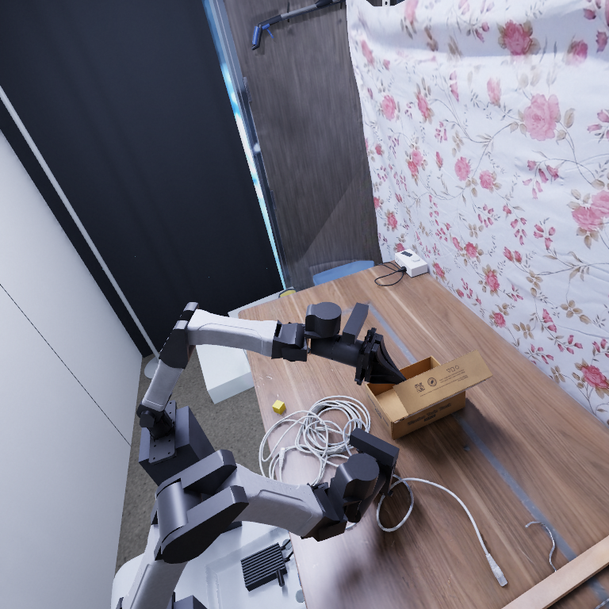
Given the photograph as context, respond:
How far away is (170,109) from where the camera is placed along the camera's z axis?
202.1cm

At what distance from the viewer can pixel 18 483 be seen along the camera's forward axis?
50.14 inches

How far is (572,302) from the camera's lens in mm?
832

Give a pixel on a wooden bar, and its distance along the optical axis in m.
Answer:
[556,588], 0.628 m

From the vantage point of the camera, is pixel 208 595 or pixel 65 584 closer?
pixel 208 595

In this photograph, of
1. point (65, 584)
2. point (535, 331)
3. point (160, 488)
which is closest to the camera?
point (160, 488)

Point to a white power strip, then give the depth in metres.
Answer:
(415, 266), 1.420 metres

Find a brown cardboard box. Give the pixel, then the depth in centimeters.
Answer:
(426,390), 76.8 centimeters

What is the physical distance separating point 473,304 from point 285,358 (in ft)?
2.33

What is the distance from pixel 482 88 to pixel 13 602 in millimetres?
1849

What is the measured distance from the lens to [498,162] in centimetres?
88.3

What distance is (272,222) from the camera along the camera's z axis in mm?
2541

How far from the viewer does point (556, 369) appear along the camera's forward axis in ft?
3.11

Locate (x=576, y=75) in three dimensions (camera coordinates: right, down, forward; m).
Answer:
(0.463, -0.390, 0.649)

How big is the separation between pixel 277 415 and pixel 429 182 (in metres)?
0.83

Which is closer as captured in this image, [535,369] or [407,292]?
[535,369]

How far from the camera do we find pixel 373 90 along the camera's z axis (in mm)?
1273

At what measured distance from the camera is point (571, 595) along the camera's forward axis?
62.8cm

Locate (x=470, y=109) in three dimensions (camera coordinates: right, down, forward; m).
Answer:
(0.386, -0.454, 0.884)

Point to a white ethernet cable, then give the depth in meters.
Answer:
[315, 410], 1.023 meters

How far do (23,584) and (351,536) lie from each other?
110.4cm
